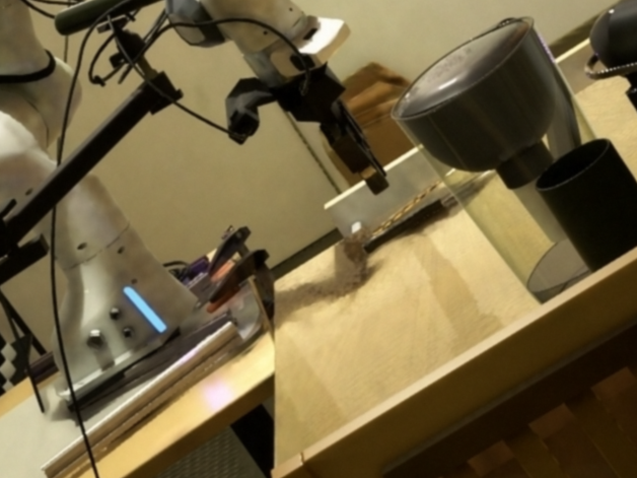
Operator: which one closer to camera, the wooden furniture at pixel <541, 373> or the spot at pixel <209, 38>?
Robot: The wooden furniture at pixel <541, 373>.
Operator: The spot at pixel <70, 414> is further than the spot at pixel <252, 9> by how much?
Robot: 0.69m.
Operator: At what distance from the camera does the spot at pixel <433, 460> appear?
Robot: 3.35m.
